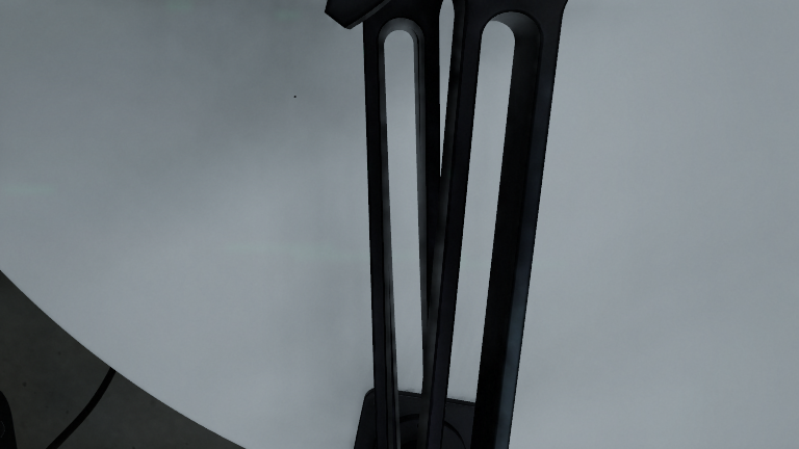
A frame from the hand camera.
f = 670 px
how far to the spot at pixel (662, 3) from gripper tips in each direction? right: 127 mm, up: 63 mm, forward: 304 mm
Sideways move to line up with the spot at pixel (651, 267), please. right: 135 mm
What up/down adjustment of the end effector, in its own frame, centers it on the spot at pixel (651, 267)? down: 82 mm
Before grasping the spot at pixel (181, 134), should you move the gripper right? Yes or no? no
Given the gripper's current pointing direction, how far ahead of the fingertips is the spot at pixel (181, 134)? 304 mm
